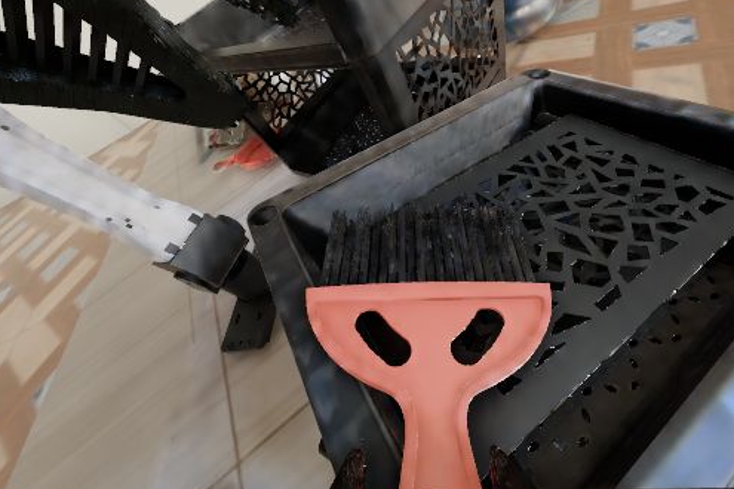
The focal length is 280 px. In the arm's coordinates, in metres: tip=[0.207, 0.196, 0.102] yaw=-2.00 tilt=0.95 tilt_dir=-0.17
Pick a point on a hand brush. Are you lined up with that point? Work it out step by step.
Hand brush: pixel (444, 305)
Spot straight below the gripper: (434, 457)
Gap right in the image ≈ 0.005 m
Gap up in the image ≈ 0.064 m
Image right, in the arm's axes = (cos(yaw), sin(yaw)) = (cos(-2.00), sin(-2.00)) = (-0.416, -0.909)
Image up, in the arm's axes = (-sin(yaw), cos(yaw)) = (0.909, -0.416)
Move = gap right × image right + gap up × image up = 0.005 × (-0.416, -0.909) + 0.064 × (0.909, -0.416) = (0.056, -0.031) m
Goal = tip + move = (0.207, 0.196) + (0.056, -0.031) = (0.263, 0.165) m
Length of the move = √(0.056² + (-0.031)²) = 0.064 m
Lined up (within 0.02 m)? 0.064 ≥ 0.02, so no
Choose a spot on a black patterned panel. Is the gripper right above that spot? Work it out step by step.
Black patterned panel: pixel (487, 412)
Spot straight below the gripper: (434, 457)
Gap right in the image ≈ 0.019 m
Gap up in the image ≈ 0.015 m
Image right, in the arm's axes = (cos(yaw), sin(yaw)) = (cos(-2.00), sin(-2.00)) = (-0.416, -0.909)
Image up, in the arm's axes = (-sin(yaw), cos(yaw)) = (0.909, -0.416)
Move = gap right × image right + gap up × image up = 0.019 × (-0.416, -0.909) + 0.015 × (0.909, -0.416) = (0.006, -0.024) m
Goal = tip + move = (0.207, 0.196) + (0.006, -0.024) = (0.213, 0.172) m
Length of the move = √(0.006² + (-0.024)²) = 0.025 m
Lined up (within 0.02 m)? 0.025 ≥ 0.02, so no
